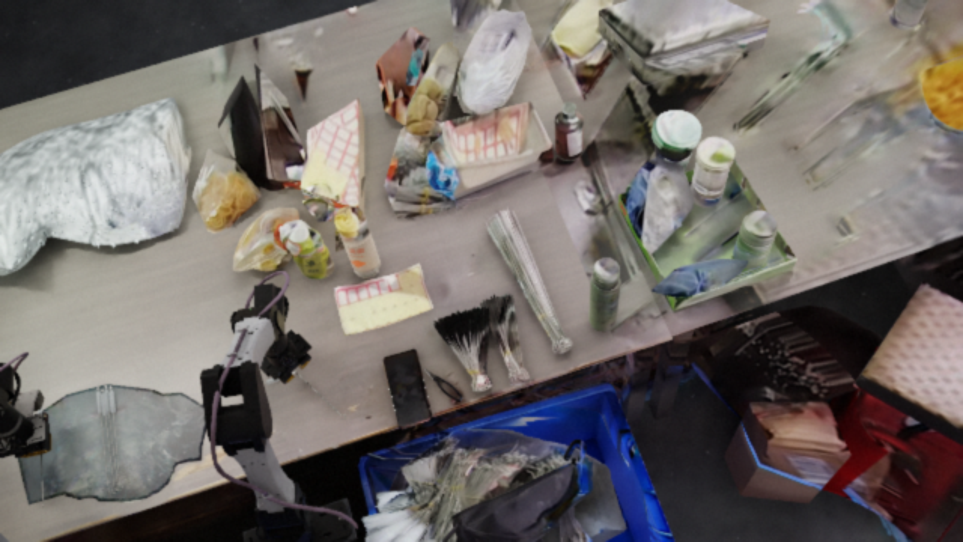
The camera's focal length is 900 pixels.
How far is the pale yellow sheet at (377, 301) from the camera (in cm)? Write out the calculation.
Physical span ≈ 20.1 cm
Opposite edges: (338, 313), (427, 287)
Apparent span = sqrt((427 - 338)^2 + (313 - 287)^2) = 93 px
Depth = focal length * physical span / apparent span = 900 * 20.1 / 93 = 194.5 cm
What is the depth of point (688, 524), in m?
2.362
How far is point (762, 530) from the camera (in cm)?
233.8
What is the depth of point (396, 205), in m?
2.094
